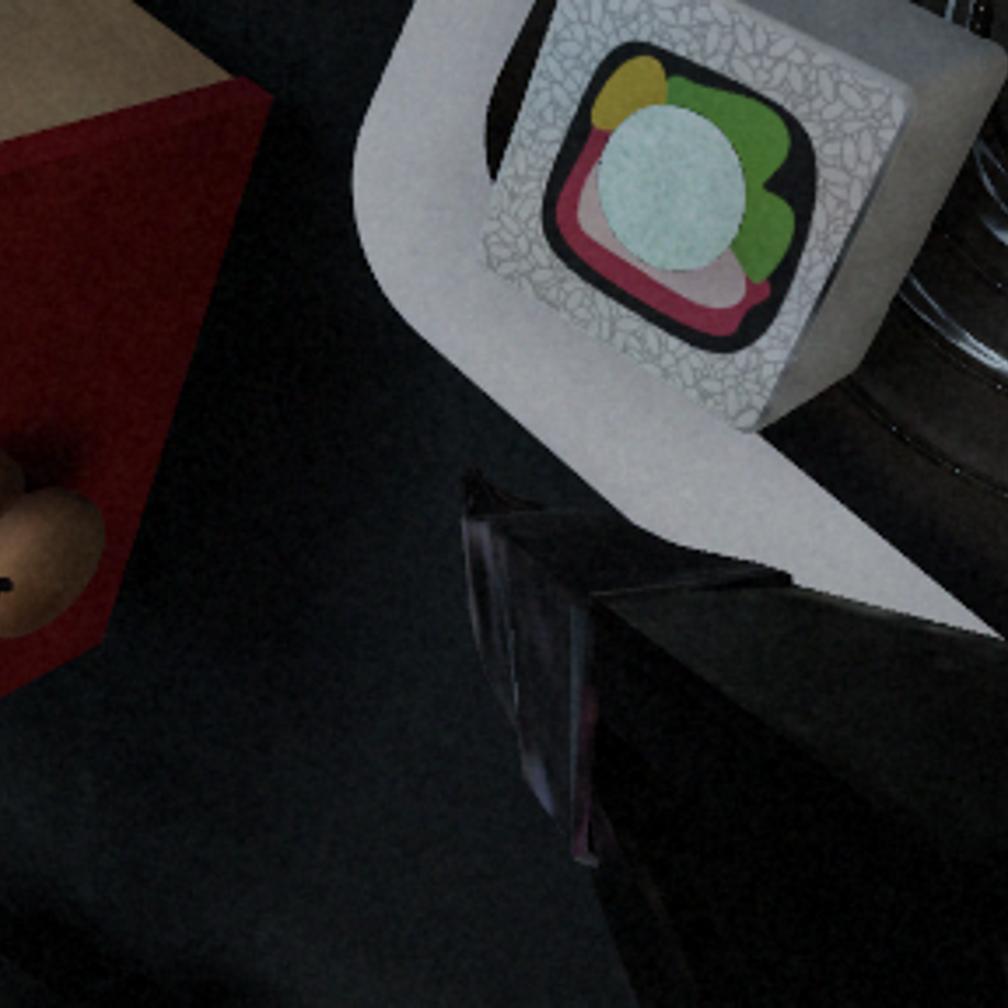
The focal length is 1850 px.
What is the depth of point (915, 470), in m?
0.189
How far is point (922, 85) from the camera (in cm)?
15.7
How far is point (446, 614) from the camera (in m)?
0.288
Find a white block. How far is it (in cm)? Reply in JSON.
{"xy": [768, 260], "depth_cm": 16.9}
